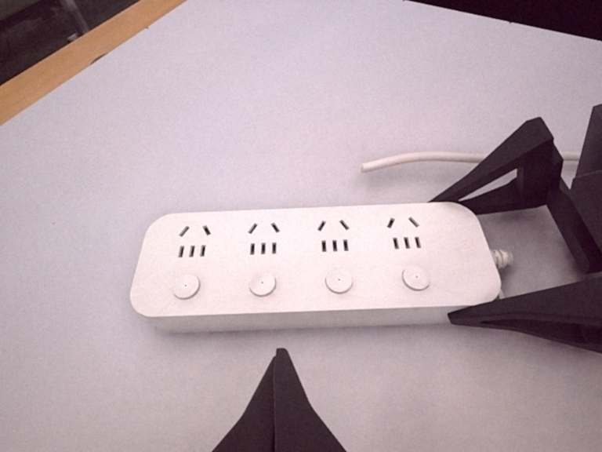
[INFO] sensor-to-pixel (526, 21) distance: 47.0 inches
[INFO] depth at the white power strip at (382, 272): 7.4 inches
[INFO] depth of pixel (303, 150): 11.2 inches
